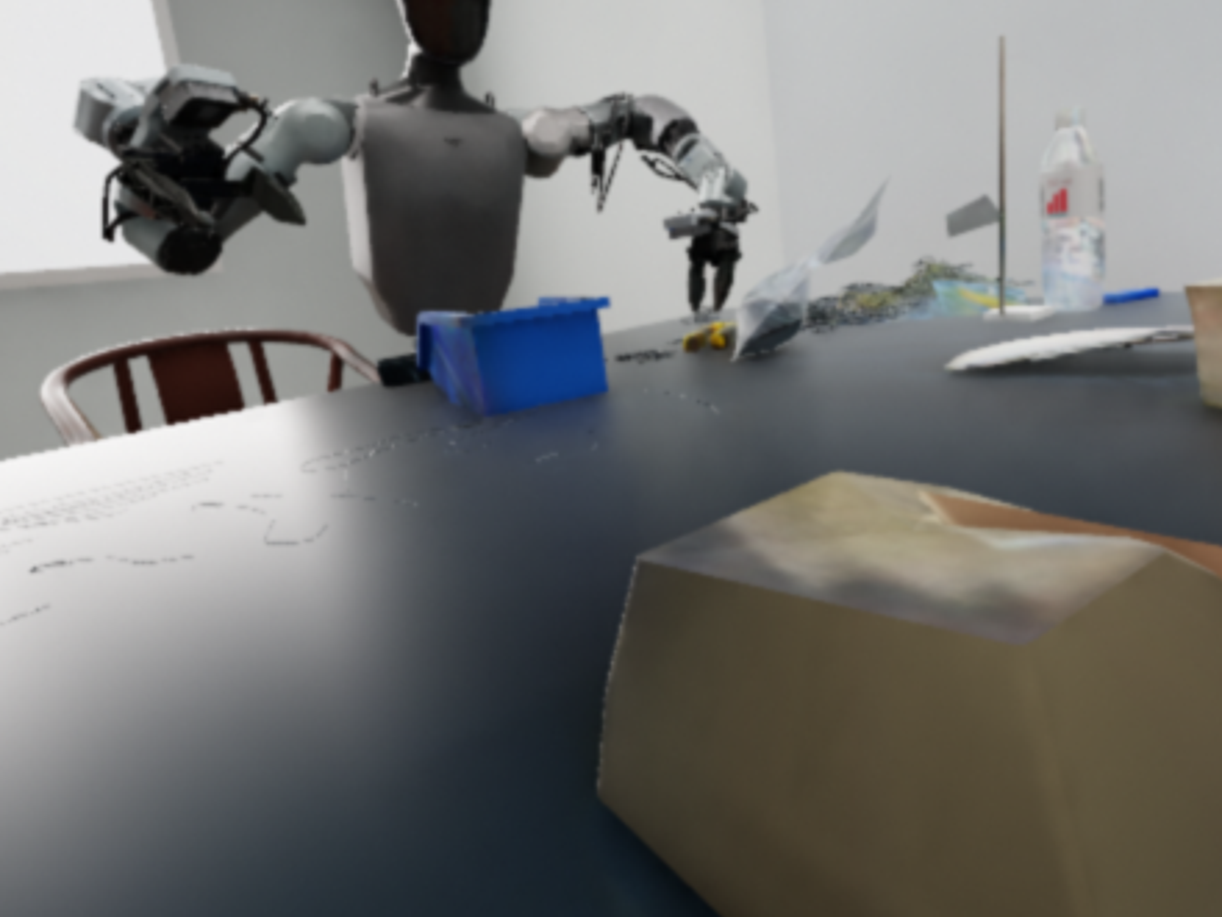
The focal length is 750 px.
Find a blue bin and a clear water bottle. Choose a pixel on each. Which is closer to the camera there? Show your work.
Blue bin: at (487, 357), depth: about 58.4 cm
Clear water bottle: at (1067, 154), depth: about 81.6 cm
Compare the depths: 58.4 < 81.6
Closer to the camera: blue bin
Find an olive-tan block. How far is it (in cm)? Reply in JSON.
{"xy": [901, 701], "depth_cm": 10.9}
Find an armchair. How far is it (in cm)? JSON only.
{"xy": [190, 362], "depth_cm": 165.9}
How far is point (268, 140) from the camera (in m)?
0.808
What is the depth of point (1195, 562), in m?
0.139
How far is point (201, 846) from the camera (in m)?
0.160
